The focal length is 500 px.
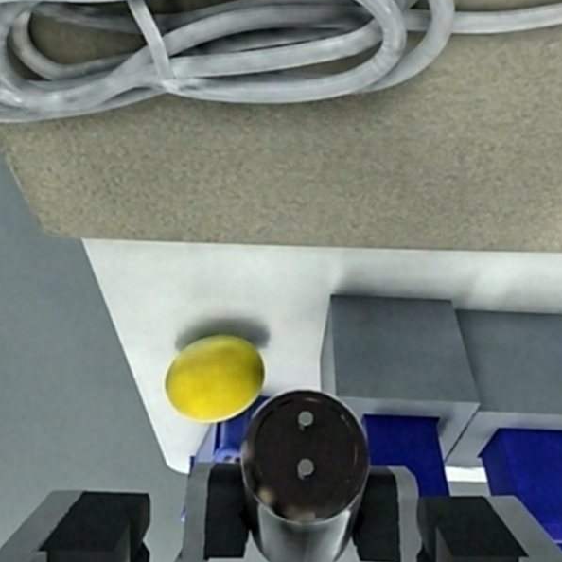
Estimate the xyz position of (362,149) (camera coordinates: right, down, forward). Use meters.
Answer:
(0.038, -0.062, 0.226)

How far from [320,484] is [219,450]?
364mm

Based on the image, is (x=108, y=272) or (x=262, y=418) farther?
(x=108, y=272)

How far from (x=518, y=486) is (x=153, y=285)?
27.0 centimetres

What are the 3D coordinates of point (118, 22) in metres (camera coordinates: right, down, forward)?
(-0.062, -0.098, 0.177)

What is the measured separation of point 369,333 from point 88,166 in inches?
8.36

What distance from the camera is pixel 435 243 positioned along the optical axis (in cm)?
27.4

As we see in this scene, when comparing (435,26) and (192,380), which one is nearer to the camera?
(435,26)

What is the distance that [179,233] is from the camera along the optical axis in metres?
0.274

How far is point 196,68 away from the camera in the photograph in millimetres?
170

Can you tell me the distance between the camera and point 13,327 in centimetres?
181.3

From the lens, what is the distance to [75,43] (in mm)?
190

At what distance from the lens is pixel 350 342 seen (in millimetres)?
350

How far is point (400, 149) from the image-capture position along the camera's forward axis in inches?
8.89

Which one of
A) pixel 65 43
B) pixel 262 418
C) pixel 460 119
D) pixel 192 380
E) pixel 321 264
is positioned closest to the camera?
pixel 262 418

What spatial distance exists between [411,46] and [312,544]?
169 millimetres

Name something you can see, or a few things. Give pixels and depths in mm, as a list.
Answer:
- grey box [411,370]: 338 mm
- capacitor [316,521]: 106 mm
- yellow lemon [209,384]: 379 mm

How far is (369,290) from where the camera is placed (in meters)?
0.372
